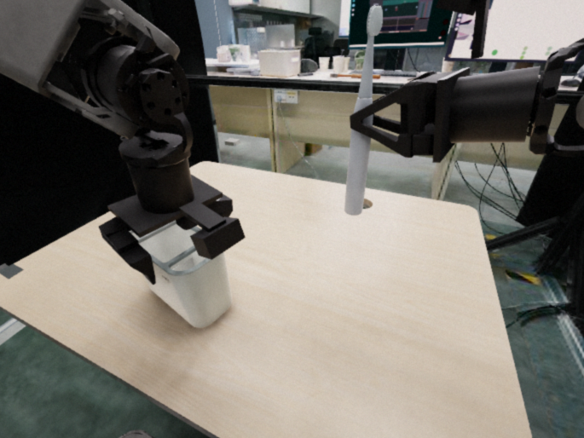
<question>distance camera the white toothbrush seen at [357, 175]
Roughly is fine. Don't use digits.</question>
<answer>Thirteen inches.</answer>
<question>Which is further into the scene, pixel [361, 424] or pixel [353, 308]?</question>
<answer>Pixel [353, 308].</answer>
<question>Which of the toothbrush holder seen at [191, 301] and pixel [354, 412] is at the front, depth-wise?</question>
<answer>Pixel [354, 412].</answer>
<question>Quick one: how much further out is pixel [214, 388] than pixel [447, 98]? Roughly is fine. Don't use digits.</question>
<answer>Four inches.</answer>
